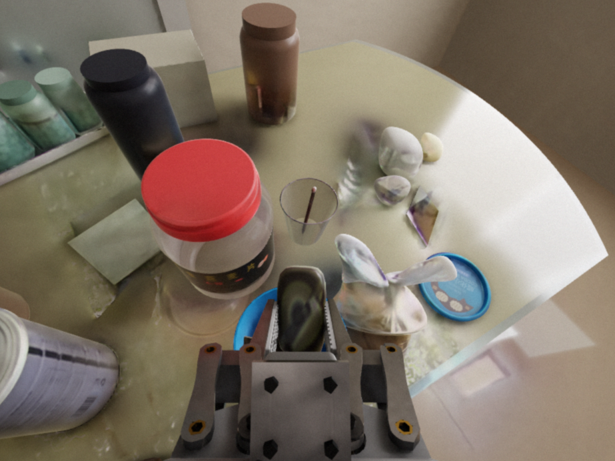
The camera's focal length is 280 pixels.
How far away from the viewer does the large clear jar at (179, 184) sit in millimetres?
Roughly 275mm.

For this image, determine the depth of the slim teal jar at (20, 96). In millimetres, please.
Roughly 451mm.

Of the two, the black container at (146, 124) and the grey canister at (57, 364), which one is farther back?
The black container.

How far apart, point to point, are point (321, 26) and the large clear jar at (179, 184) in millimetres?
Roughly 1731mm.

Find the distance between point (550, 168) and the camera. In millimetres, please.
Roughly 641mm.

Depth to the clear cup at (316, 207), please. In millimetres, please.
Roughly 482mm.

